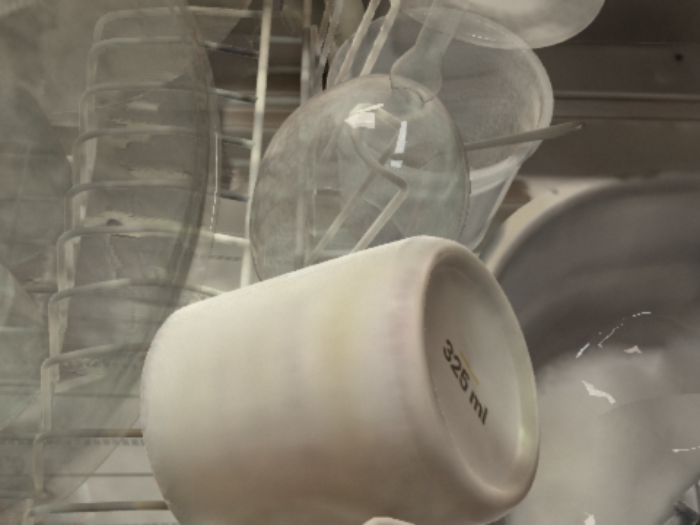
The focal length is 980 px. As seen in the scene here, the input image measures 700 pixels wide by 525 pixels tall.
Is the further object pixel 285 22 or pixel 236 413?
pixel 285 22

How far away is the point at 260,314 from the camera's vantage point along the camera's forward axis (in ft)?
0.894

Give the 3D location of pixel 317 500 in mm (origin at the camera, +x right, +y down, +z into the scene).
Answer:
(-9, 63, 260)

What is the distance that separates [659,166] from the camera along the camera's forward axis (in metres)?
0.508

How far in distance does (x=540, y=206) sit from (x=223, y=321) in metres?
0.253

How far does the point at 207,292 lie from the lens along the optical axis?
0.337m

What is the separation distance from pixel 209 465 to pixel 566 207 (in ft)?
0.929

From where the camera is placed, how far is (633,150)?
513 mm

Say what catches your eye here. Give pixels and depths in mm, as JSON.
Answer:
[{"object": "wire dish rack", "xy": [218, 238], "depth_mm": 352}, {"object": "thin rod", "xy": [570, 127], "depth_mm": 379}]

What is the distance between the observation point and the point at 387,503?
0.832ft

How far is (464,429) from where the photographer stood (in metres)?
0.261

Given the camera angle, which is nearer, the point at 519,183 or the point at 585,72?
the point at 519,183

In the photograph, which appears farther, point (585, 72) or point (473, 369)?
point (585, 72)

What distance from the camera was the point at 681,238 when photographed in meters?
0.539

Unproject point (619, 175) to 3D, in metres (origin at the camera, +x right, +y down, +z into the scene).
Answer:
(0.138, -0.044, 0.504)

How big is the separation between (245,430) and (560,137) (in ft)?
1.013

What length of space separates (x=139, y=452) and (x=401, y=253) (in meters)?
0.205

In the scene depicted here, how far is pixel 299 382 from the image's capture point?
25.4cm
